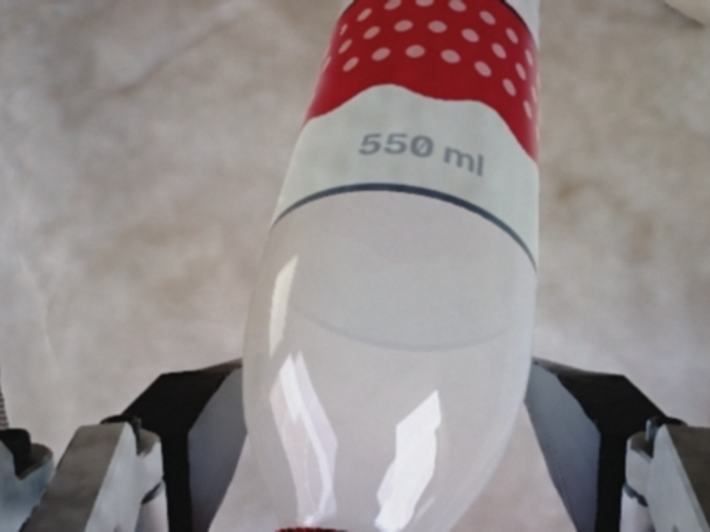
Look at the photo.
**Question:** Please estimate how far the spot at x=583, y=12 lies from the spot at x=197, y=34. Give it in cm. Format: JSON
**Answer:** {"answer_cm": 45}

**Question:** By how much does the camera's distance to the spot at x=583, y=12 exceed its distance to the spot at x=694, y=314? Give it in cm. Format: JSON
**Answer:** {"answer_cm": 36}

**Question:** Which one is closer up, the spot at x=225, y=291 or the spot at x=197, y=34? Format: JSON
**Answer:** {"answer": "spot at x=225, y=291"}

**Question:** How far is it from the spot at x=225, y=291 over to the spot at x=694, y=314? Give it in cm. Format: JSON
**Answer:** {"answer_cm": 30}

